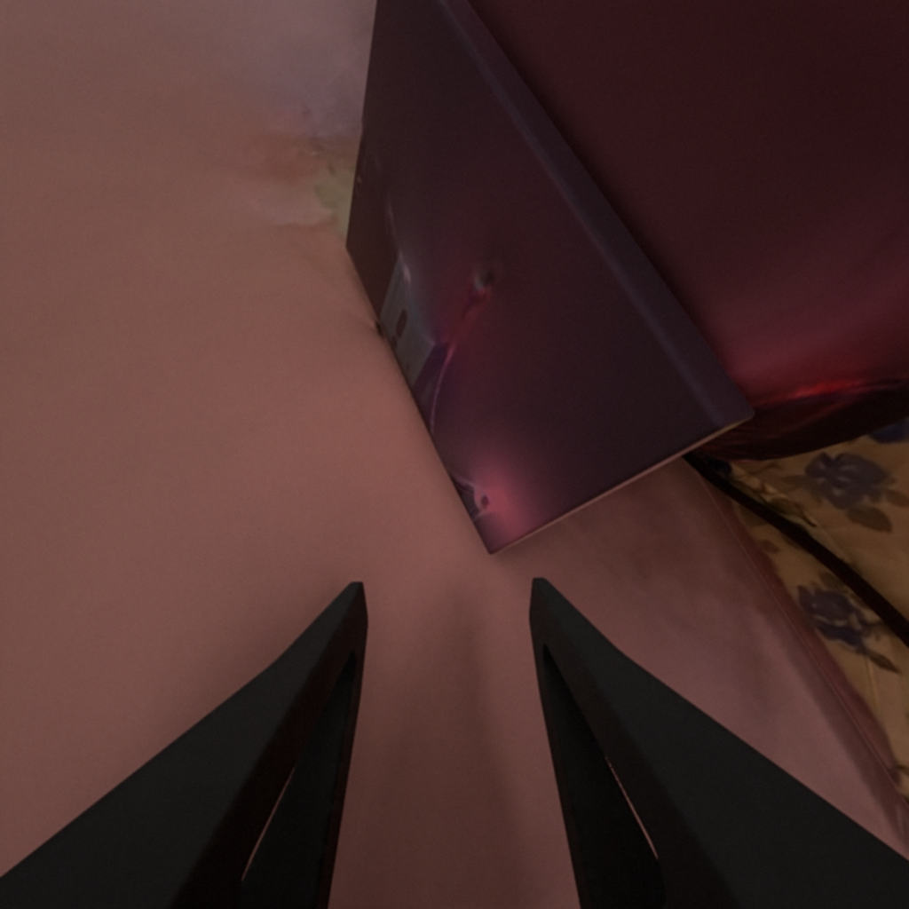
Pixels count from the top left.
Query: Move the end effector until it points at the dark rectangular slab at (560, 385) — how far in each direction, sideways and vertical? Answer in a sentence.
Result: You point straight at the dark rectangular slab at (560, 385) after moving 1in right and 2in up.
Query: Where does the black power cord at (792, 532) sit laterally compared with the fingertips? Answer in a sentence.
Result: The sideways correction needed to align the end effector with the black power cord at (792, 532) is 5in right.
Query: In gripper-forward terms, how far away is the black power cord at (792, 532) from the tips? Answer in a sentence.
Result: Looking down the gripper's axis, the fingertips are behind the black power cord at (792, 532) by 2in.
